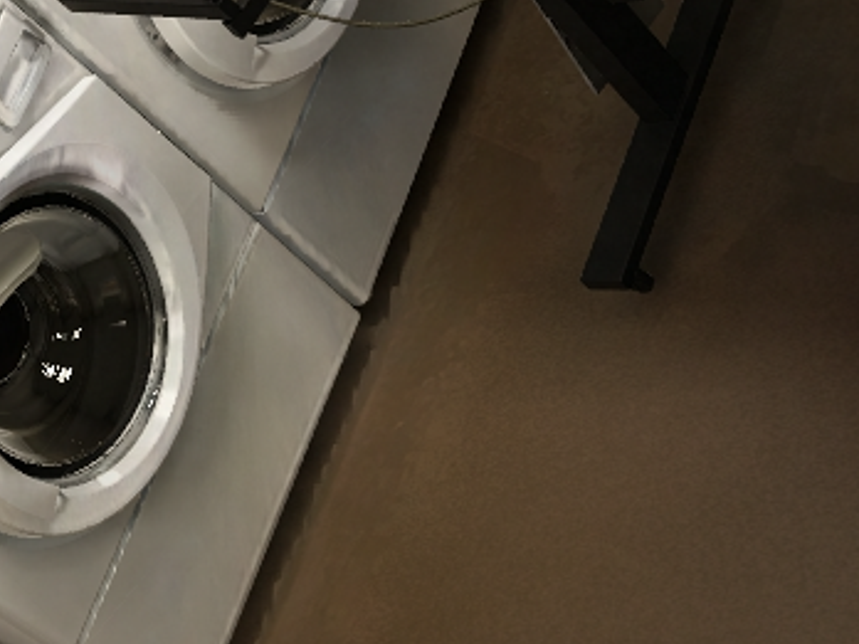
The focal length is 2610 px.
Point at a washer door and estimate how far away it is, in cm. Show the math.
Pixel: (33, 349)
Edges: (40, 537), (74, 86)
Apparent span = sqrt((74 - 40)^2 + (537 - 86)^2) = 452 px
Physical span: about 58.5 cm
Depth = focal length * physical span / apparent span = 2610 * 58.5 / 452 = 337.8 cm
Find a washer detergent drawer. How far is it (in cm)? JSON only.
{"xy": [30, 53], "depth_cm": 339.2}
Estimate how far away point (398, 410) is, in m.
3.80
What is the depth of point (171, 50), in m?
3.60
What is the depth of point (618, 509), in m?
3.46
